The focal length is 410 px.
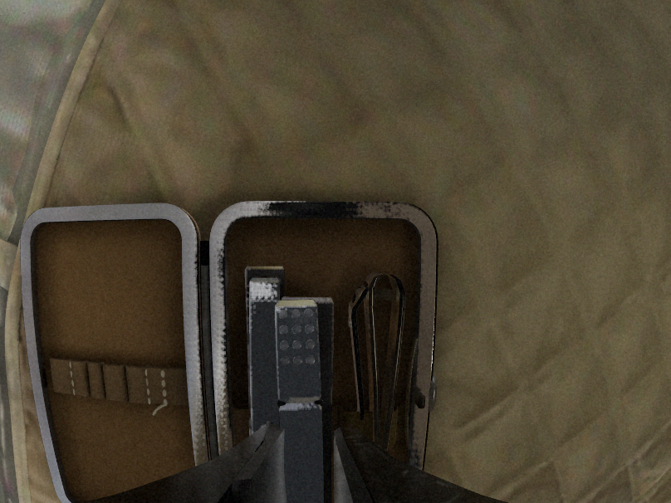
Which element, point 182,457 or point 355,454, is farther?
point 182,457

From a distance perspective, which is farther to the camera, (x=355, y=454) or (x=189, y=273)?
(x=189, y=273)

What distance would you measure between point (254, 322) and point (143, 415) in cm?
4.9

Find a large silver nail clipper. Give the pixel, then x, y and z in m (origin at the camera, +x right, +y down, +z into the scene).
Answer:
[312, 406], at (-0.005, 0.037, 0.092)

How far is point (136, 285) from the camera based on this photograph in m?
0.107

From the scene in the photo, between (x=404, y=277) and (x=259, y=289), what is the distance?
0.130 ft

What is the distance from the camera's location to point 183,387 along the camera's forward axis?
4.23 inches

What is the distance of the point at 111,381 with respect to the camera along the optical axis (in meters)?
0.104

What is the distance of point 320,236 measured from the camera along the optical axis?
11.0 cm

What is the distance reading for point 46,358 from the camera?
10.4cm

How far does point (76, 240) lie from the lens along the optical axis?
106 millimetres

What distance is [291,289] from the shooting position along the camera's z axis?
11.0 cm

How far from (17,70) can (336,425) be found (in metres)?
0.173

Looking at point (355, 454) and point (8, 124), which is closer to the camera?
point (355, 454)

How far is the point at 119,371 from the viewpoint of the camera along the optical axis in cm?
10.5

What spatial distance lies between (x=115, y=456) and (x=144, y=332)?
1.83 inches

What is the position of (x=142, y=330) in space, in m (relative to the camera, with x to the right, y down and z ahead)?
(-0.056, 0.023, 0.108)

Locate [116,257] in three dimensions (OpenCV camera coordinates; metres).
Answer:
(-0.063, 0.002, 0.107)
